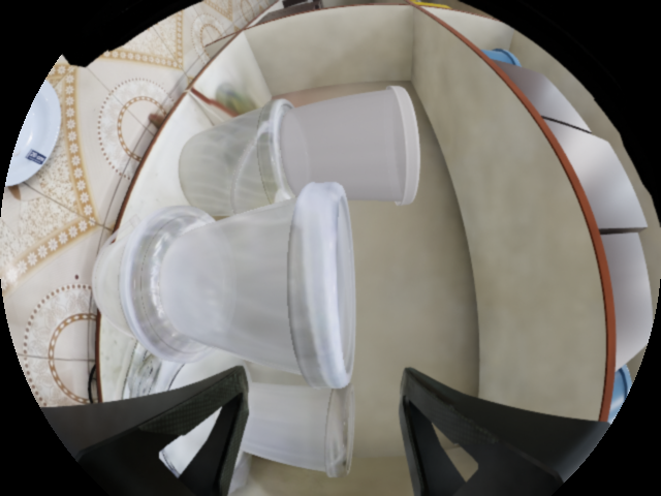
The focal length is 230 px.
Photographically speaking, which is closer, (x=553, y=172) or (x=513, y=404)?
(x=553, y=172)

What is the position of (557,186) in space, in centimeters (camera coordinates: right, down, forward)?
(27.5, -7.5, 17.2)

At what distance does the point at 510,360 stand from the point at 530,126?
0.366m

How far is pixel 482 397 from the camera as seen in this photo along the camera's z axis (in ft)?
1.101

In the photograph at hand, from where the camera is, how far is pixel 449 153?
523mm

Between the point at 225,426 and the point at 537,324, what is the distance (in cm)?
36.9

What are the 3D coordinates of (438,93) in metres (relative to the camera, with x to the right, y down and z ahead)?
(0.307, -0.440, 0.496)

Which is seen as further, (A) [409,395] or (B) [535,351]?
(B) [535,351]

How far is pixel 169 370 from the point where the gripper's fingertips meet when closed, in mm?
233

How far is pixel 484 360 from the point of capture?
36.2cm

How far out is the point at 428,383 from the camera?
2.46 inches

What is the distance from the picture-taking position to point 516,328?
26.8 cm

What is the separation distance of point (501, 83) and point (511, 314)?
1.253ft

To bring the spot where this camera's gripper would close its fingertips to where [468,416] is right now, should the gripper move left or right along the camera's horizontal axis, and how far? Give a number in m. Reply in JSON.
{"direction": "right", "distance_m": 0.036}

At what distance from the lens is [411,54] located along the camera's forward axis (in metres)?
0.605

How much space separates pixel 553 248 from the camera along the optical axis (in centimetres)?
19.2

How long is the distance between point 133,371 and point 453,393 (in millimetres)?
394

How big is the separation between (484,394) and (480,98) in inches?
23.20

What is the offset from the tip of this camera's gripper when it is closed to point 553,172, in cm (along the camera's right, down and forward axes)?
(27.9, -14.9, 9.3)

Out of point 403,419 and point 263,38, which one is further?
point 263,38

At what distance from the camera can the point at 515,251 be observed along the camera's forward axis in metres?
0.283

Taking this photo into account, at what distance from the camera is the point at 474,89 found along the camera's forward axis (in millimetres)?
311

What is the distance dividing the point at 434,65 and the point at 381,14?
0.948 feet

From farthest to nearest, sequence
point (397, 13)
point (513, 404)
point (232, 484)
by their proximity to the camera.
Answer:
1. point (397, 13)
2. point (513, 404)
3. point (232, 484)

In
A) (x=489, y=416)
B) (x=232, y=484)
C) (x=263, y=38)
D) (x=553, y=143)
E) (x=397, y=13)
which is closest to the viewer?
(x=489, y=416)

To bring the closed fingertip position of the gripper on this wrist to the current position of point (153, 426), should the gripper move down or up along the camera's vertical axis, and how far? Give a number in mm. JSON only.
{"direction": "up", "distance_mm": 18}

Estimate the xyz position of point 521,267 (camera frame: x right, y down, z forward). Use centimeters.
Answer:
(29.7, 3.0, 26.9)
